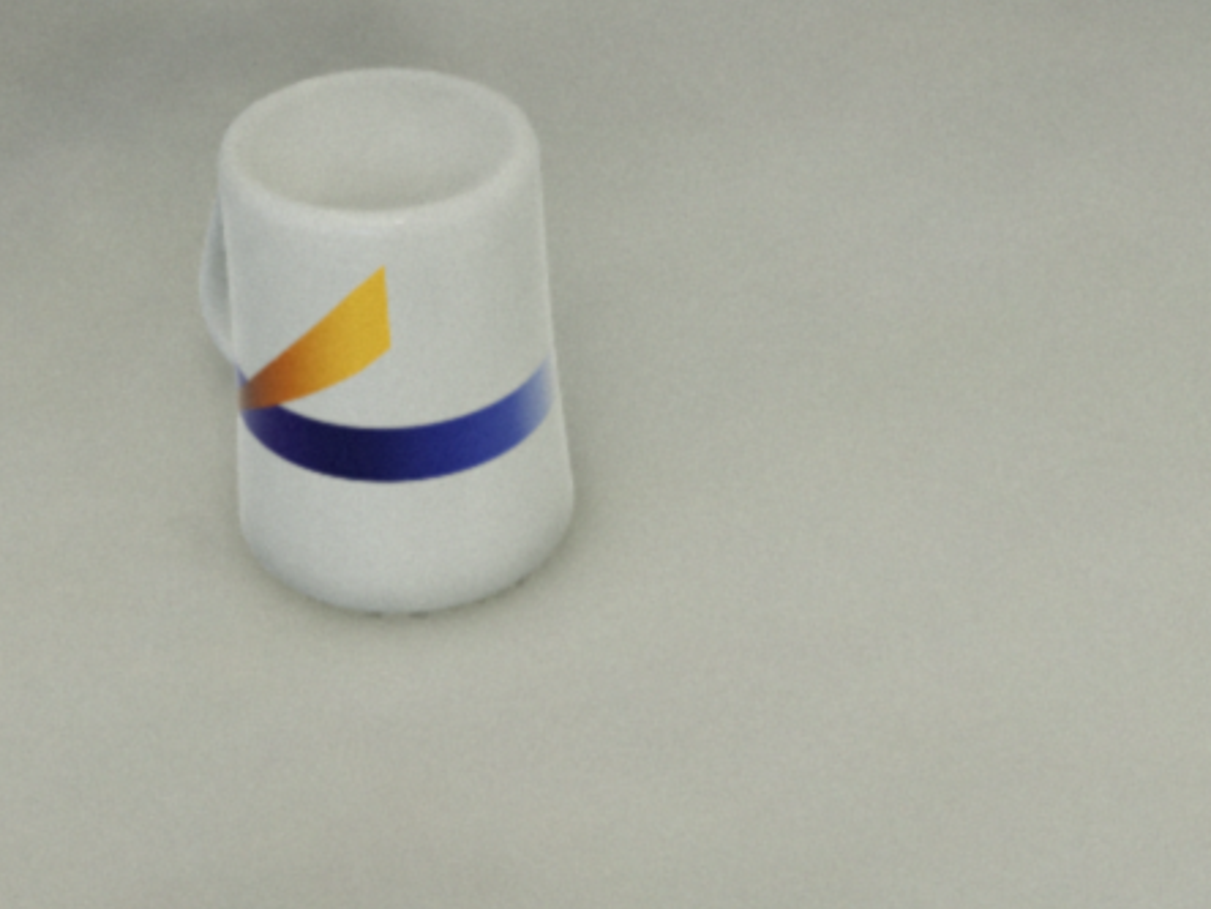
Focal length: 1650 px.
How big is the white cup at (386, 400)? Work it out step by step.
Actual size ≈ 12.1 cm
Endpoints: (354, 71), (408, 613)
Apparent size = √((408 − 354)² + (613 − 71)²) = 545 px
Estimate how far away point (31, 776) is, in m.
0.356
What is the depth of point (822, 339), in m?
0.464
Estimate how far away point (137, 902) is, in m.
0.333
